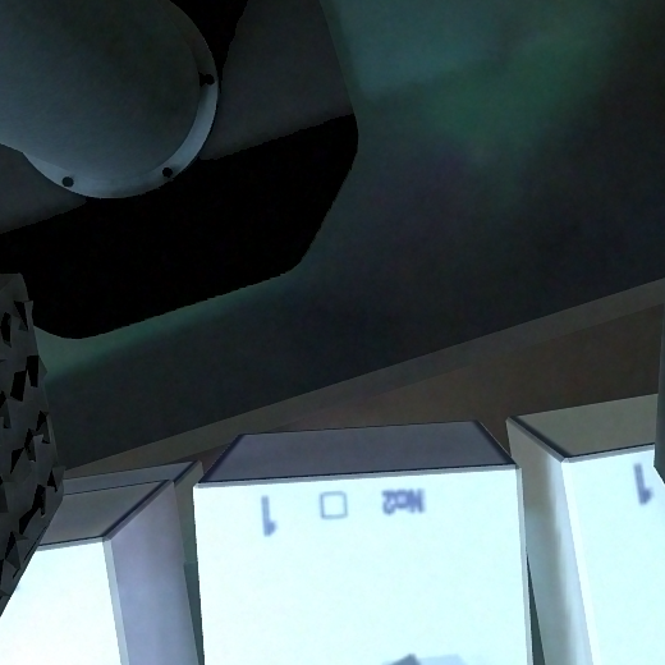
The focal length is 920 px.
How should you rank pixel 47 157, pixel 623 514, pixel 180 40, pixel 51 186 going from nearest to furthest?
pixel 623 514, pixel 47 157, pixel 180 40, pixel 51 186

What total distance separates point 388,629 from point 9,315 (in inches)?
2.82

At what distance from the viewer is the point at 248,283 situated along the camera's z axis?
0.913m

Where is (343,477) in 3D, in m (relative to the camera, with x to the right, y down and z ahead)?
(0.001, 0.020, 0.126)

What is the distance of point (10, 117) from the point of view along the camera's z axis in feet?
1.905

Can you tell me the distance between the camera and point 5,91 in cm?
53.2

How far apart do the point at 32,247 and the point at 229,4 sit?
12.24 inches

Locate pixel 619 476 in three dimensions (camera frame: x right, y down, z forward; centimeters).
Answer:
(3.9, 2.0, 12.5)

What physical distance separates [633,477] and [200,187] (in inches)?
32.29

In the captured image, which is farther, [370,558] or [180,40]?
[180,40]

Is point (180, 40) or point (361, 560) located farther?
point (180, 40)

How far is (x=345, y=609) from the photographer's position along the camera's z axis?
0.127m

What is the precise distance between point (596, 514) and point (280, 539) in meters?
0.043

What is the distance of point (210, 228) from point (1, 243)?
0.210 metres

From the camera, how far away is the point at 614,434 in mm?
137

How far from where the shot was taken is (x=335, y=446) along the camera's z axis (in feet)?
0.490

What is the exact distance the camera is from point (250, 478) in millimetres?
128

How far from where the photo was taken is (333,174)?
90.6cm

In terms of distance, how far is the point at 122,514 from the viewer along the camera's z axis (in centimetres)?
14.6

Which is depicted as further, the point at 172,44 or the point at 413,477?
the point at 172,44

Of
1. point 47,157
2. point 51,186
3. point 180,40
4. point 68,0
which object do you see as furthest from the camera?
point 51,186

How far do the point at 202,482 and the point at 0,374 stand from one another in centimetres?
5.0

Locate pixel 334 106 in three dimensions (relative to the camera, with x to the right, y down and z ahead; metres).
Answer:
(0.002, -0.223, 0.902)
